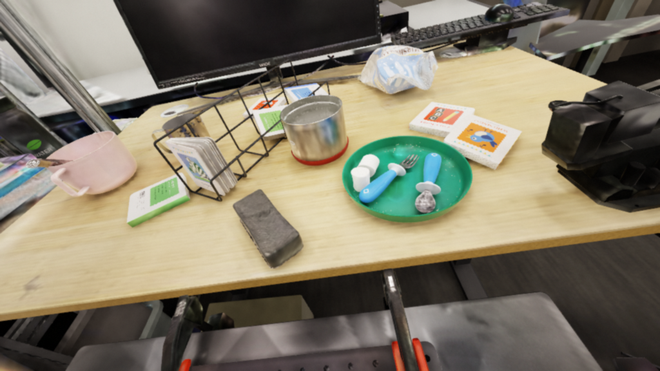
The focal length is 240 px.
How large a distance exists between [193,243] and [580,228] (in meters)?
0.50

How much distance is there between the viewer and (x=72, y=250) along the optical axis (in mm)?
398

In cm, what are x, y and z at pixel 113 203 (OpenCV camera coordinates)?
(-42.8, 3.6, 47.7)

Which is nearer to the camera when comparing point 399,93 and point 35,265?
point 35,265

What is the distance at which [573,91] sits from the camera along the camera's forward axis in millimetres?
473

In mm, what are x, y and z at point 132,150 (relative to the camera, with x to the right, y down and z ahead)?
(-531, -94, 648)

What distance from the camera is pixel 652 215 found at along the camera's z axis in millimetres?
267

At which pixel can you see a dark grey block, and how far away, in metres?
[275, 232], 0.307 metres

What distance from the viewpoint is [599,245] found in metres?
0.97

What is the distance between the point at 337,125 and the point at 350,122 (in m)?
0.14

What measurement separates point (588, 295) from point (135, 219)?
4.497 feet

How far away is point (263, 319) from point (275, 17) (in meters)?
0.95

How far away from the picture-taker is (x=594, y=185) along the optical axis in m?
0.29

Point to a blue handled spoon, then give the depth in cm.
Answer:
(428, 203), 32.4 cm

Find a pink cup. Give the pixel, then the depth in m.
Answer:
[94,152], 0.458 m

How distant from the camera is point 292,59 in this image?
743 mm

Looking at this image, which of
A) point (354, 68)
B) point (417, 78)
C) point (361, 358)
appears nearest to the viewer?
point (361, 358)

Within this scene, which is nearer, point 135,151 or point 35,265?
point 35,265

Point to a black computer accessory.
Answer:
[481,26]

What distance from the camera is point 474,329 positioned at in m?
0.26

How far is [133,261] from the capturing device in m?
0.36
